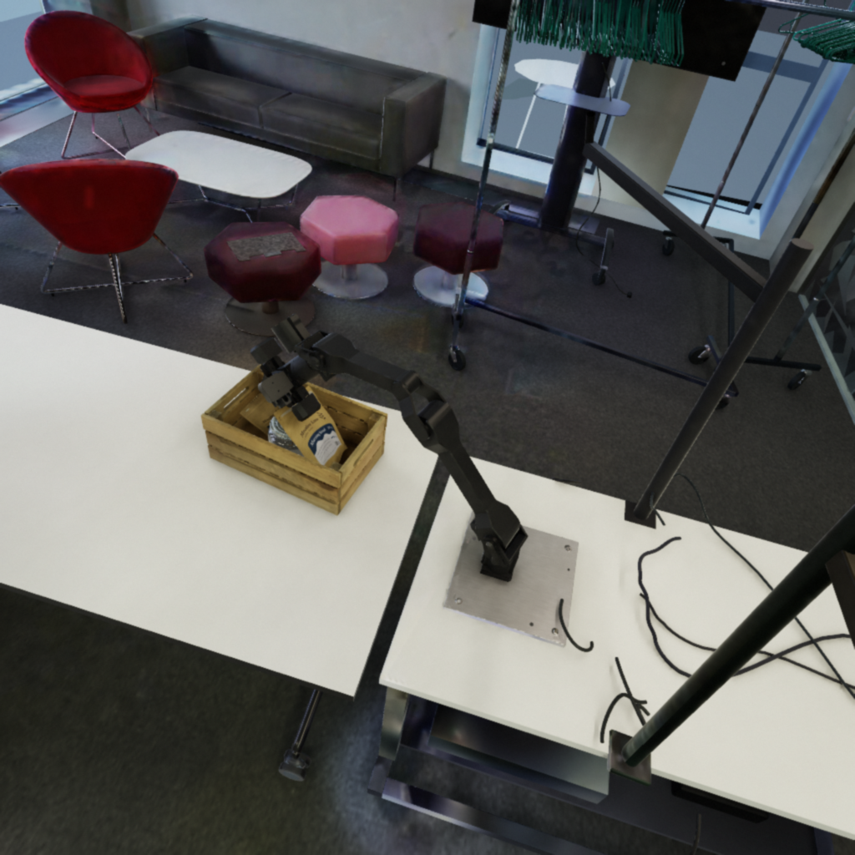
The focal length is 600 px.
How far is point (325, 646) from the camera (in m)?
1.128
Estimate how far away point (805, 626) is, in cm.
125.1
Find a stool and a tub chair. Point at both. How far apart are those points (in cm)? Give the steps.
Stool: pixel (255, 296), depth ≈ 275.5 cm
Tub chair: pixel (119, 194), depth ≈ 252.6 cm
Gap across the image ≈ 63.9 cm
Depth gap = 275.5 − 252.6 = 22.9 cm
Straight-line distance = √(gap across the image² + depth gap²) = √(63.9² + 22.9²) = 67.9 cm
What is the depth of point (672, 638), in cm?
119.9
